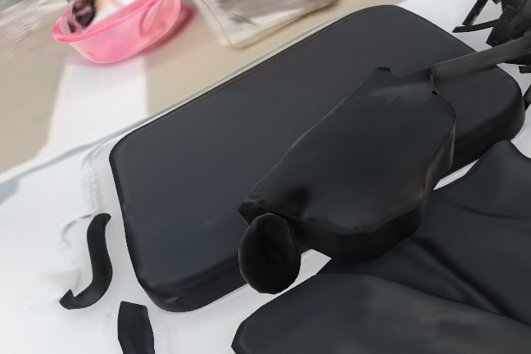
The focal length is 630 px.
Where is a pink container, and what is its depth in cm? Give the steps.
Location: (117, 37)
Endpoints: (53, 36), (169, 29)
Size in the image = √((169 - 53)² + (36 - 29)²) = 116 px
Real size ≈ 21.5 cm
Depth = focal length × real size / size in the image = 630 × 21.5 / 116 = 116.8 cm
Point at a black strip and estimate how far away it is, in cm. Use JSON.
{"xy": [83, 300], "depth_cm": 66.9}
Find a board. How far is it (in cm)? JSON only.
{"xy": [240, 35], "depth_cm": 103.0}
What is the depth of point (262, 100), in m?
0.805
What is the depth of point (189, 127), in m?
0.829
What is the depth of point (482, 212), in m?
0.563
